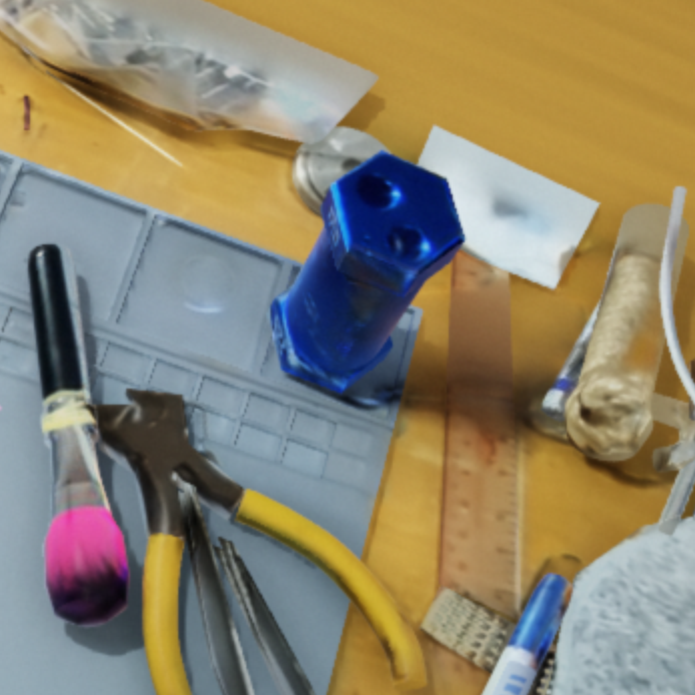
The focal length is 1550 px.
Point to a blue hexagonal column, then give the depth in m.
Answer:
(379, 231), 0.434 m

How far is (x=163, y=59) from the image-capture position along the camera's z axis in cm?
52.3

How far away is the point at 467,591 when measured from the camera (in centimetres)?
47.9

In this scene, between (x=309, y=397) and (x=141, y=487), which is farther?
(x=309, y=397)

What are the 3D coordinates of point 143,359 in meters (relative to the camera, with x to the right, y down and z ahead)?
(-0.063, 0.004, 0.483)

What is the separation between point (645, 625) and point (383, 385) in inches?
4.50

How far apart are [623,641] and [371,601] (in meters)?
0.083

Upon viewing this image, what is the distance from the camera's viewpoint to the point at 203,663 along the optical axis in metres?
0.442

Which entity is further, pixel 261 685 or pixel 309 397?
pixel 309 397

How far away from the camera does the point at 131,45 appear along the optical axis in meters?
0.523

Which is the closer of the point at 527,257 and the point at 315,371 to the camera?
the point at 315,371

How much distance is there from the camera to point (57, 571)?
424 mm

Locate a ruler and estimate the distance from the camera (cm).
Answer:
[485,487], 49.7 cm

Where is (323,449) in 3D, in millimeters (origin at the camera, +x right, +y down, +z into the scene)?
(-8, 32, 485)

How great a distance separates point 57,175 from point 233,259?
0.061m

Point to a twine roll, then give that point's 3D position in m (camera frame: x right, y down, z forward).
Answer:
[623, 349], at (0.092, 0.001, 0.510)

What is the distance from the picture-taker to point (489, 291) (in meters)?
0.533

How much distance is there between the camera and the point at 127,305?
491mm

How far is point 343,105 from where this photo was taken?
539mm

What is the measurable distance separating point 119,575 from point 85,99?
0.571ft

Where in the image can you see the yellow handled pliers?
[153, 445]
